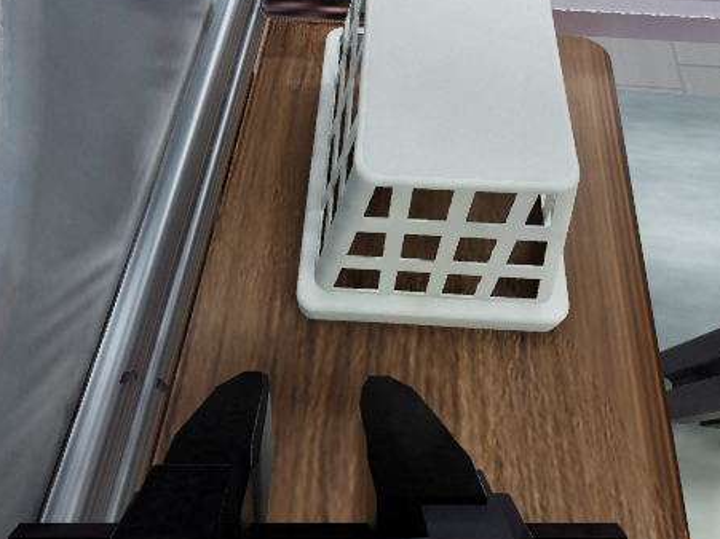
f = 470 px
From the lens, the white basket at x=468, y=91 is about 14.0cm away.
From the lens, the spot at x=647, y=74 is about 143.3cm away.
From the lens, the spot at x=573, y=295 is about 18.6cm away.
From the lens, the spot at x=296, y=314 is about 17.7cm away.
From the lens, the spot at x=714, y=115 is about 39.8cm away.
From the lens, the spot at x=663, y=99 is about 40.3cm away.
